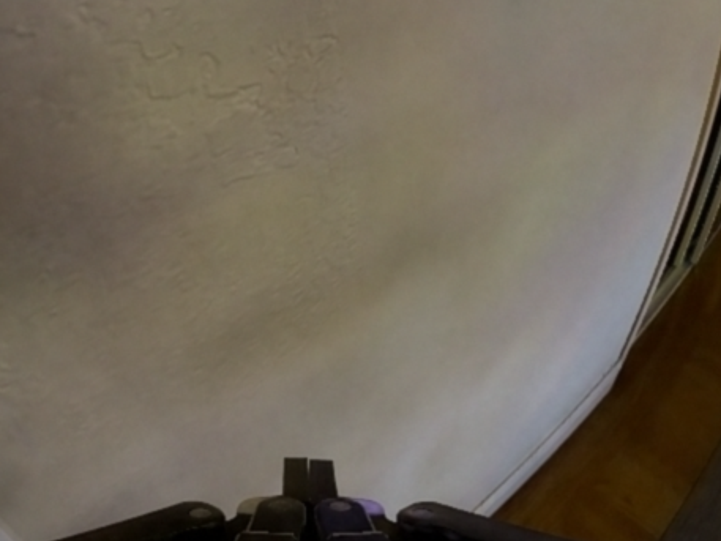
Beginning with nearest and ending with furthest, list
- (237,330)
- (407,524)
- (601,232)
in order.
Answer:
1. (407,524)
2. (237,330)
3. (601,232)

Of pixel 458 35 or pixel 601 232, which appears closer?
pixel 458 35

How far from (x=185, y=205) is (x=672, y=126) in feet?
2.92

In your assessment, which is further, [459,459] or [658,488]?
[658,488]

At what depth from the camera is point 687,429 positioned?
1.45 m

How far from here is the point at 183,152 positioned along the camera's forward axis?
0.28m

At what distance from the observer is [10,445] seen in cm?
28.5

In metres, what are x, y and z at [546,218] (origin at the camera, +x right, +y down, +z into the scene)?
(0.215, -0.057, 0.639)

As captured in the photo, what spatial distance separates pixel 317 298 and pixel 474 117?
0.19 m

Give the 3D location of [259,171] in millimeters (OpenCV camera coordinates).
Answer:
(-57, -56, 318)

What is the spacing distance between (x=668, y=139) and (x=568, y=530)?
0.93 meters

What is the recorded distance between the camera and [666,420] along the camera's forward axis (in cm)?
148.6

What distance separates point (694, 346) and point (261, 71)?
73.53 inches

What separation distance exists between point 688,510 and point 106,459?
146.0 centimetres

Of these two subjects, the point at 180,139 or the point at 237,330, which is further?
the point at 237,330

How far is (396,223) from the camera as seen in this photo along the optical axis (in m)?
0.44

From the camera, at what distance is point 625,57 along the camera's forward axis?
0.60m

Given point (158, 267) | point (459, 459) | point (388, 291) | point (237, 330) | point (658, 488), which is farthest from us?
point (658, 488)

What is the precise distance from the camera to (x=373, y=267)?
0.44 meters

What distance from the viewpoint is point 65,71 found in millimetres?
213

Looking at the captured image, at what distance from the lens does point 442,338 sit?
595mm

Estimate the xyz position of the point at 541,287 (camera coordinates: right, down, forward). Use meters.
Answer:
(0.240, 0.025, 0.739)

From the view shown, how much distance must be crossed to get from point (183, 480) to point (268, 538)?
1.154ft
